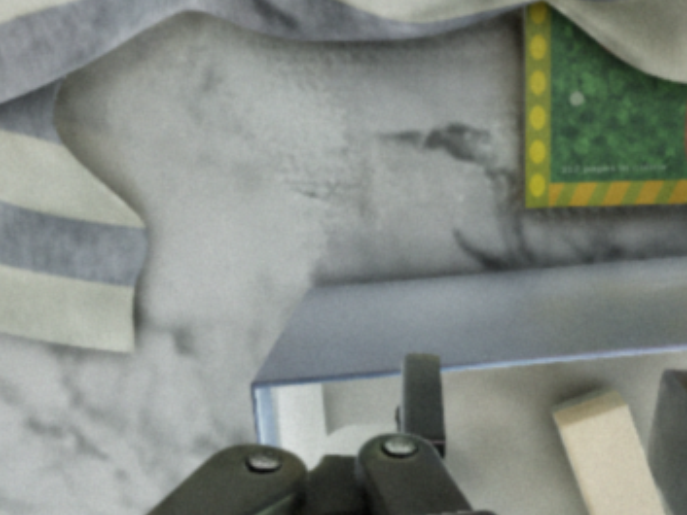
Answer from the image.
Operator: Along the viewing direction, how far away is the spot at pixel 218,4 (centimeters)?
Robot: 27.6 centimeters, roughly.
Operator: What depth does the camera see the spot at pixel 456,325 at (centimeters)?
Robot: 24.0 centimeters from the camera.
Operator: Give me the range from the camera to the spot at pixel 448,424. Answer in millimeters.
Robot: The camera is 325 millimeters from the spot at pixel 448,424.
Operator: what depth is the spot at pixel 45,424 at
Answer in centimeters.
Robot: Around 33.8 centimeters.
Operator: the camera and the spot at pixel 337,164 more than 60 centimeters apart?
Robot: no
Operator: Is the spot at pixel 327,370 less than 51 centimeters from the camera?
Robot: yes
